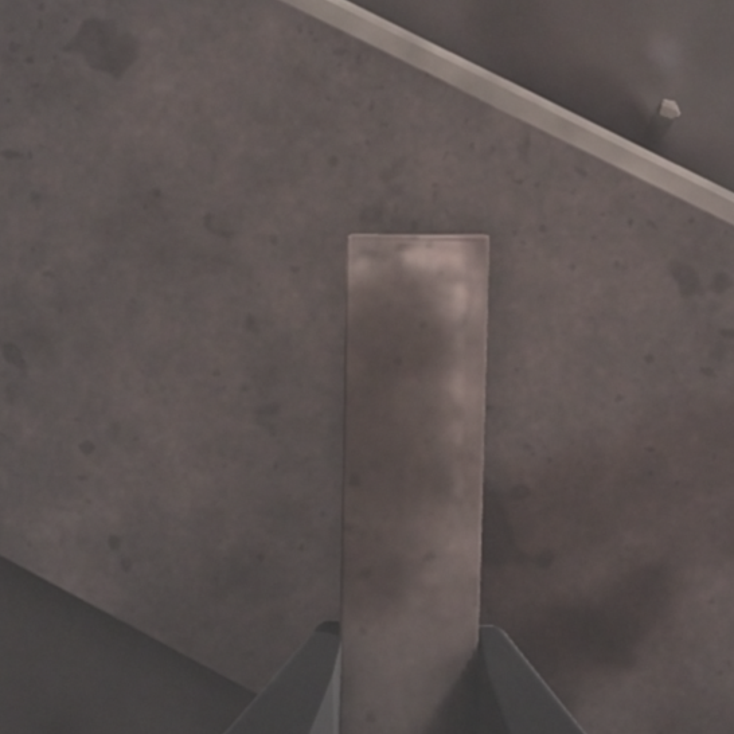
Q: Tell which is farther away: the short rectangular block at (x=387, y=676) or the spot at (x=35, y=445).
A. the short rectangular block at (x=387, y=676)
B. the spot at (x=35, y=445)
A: B.
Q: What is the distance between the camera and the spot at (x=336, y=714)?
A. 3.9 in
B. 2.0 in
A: A.
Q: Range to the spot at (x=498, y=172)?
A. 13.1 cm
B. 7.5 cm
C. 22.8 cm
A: A.
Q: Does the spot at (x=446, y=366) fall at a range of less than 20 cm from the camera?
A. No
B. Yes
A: B.
